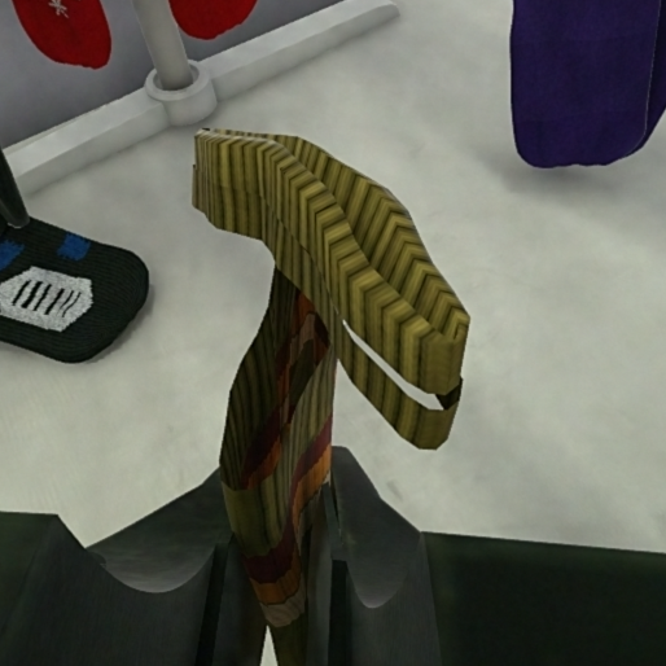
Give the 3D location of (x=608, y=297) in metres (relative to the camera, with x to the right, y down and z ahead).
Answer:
(0.157, -0.020, 0.404)

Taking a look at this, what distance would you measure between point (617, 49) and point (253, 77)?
0.281 metres

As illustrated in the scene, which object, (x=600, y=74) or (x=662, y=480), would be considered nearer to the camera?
(x=662, y=480)

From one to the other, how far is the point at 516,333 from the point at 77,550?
37.8 centimetres

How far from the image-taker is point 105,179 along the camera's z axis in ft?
1.652

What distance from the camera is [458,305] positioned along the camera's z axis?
0.072 meters

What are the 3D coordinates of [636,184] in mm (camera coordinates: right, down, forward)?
(194, -95, 455)

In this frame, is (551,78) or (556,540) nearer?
(556,540)

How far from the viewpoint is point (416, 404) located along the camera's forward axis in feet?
0.242

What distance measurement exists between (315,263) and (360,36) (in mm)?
550

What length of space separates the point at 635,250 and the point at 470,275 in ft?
0.325

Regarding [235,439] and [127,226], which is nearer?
[235,439]

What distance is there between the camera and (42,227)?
1.315 ft

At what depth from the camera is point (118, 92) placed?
0.586 m

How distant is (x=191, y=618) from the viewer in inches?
2.75

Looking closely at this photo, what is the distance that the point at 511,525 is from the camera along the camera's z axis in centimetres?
33.1

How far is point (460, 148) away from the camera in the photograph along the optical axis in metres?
0.490
